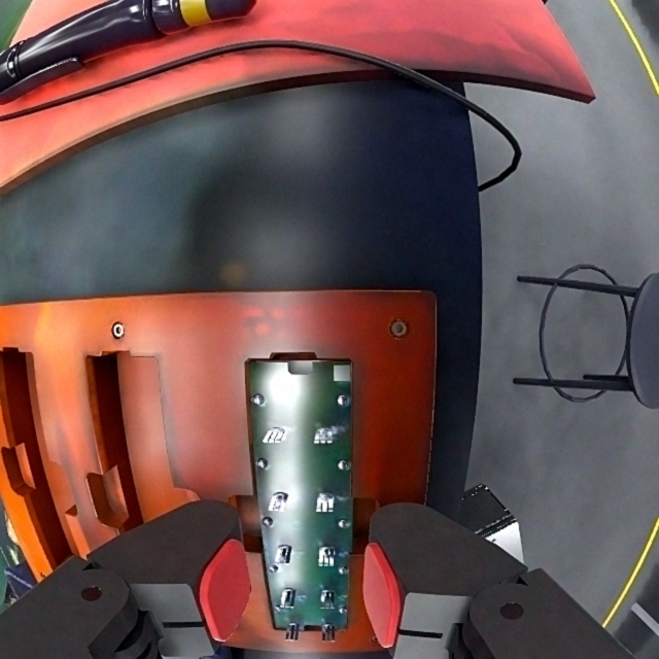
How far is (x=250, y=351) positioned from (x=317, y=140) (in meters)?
0.11

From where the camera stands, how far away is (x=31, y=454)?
148 millimetres

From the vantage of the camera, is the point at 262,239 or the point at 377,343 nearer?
the point at 377,343

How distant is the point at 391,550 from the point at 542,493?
1280 mm

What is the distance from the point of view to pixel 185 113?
155 mm

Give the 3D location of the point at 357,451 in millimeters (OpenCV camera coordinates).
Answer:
(12, 50, 130)

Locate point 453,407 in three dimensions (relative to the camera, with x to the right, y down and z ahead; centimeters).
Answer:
(6.5, 4.1, 16.4)

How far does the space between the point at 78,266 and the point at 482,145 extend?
3.718 feet

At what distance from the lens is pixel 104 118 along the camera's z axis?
5.63 inches

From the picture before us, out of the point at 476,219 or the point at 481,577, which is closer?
the point at 481,577

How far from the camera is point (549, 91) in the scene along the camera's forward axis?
15.1 centimetres

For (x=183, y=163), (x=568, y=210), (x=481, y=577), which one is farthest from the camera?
(x=568, y=210)

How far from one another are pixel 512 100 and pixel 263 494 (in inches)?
53.92

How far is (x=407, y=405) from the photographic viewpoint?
129mm

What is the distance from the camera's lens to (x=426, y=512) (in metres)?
0.10

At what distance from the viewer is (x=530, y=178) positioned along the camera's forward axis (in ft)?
2.97

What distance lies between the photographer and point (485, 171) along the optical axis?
0.90m
